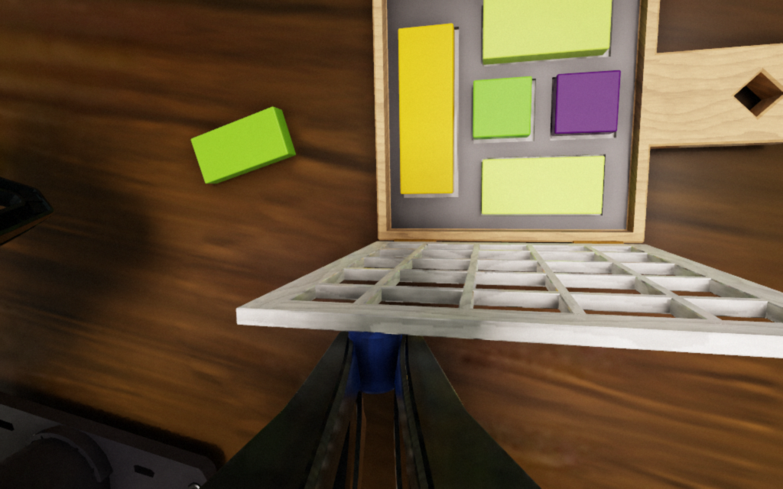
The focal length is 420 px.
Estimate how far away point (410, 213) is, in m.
0.226
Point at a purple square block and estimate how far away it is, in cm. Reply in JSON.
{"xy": [578, 108], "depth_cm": 19.4}
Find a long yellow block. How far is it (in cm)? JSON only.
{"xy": [428, 126], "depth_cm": 21.1}
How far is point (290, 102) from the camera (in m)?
0.240
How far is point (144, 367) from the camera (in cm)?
28.8
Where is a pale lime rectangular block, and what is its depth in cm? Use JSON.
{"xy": [556, 174], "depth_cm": 20.1}
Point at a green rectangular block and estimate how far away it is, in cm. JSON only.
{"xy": [248, 147], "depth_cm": 23.7}
